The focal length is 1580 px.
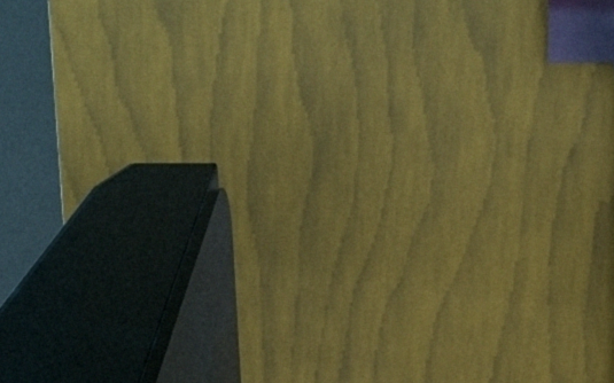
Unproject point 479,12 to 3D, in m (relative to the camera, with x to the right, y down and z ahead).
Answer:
(0.018, -0.019, 0.166)

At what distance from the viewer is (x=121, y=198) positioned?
9.0 centimetres

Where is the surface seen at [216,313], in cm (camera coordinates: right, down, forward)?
(-0.5, 0.7, 9.0)

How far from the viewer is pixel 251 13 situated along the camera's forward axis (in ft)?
0.554

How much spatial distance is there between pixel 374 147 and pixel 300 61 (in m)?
0.012

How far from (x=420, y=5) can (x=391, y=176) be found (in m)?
0.019

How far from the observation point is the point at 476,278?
177 millimetres

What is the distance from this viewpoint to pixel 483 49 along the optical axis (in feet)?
0.550

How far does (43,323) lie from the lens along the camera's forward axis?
0.248 ft

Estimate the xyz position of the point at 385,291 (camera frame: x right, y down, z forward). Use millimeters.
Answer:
(9, 11, 179)

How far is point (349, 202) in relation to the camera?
0.575 ft

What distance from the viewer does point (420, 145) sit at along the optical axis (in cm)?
17.2

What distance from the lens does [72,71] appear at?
173mm

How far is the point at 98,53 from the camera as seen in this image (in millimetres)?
172
